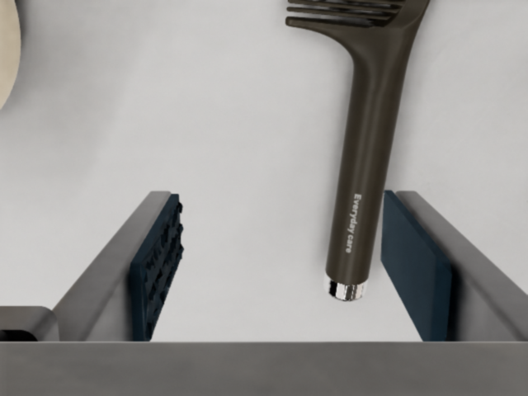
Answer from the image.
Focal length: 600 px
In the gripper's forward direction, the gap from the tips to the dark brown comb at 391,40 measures 0.05 m.
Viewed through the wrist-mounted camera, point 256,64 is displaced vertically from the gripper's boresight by 0.04 m up.
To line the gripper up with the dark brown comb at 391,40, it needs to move 0.04 m to the right.
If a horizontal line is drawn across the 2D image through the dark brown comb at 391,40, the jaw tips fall below it.
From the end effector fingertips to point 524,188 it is 0.13 m.
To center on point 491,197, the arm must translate right.
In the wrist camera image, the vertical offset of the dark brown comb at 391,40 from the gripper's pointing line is 0.05 m up.
